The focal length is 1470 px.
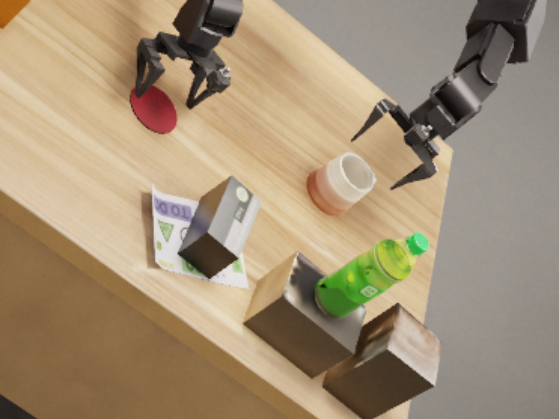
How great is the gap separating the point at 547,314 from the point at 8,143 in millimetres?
2448

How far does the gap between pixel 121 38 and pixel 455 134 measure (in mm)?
2137

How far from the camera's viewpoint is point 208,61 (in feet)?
7.35

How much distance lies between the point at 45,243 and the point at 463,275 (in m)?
2.12

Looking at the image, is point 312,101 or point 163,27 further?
point 312,101

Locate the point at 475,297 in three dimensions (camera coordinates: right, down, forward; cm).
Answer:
(52.9, 23.8, 400.9)

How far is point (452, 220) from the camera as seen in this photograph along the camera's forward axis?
13.489 feet

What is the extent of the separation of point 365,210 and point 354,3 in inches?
73.39

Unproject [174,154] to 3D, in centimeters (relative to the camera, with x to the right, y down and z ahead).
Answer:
(-16.4, -8.6, 229.1)

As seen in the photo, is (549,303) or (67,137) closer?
(67,137)

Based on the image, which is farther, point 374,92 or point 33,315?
point 374,92

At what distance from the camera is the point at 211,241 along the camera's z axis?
7.065ft

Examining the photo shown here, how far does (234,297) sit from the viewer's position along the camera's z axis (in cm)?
222.9

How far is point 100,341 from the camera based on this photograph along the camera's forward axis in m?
2.27

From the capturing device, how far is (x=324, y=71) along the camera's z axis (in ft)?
8.74

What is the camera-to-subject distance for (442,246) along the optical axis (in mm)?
4021

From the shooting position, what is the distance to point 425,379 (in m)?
2.19

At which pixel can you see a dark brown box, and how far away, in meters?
(320, 344), 2.201 meters
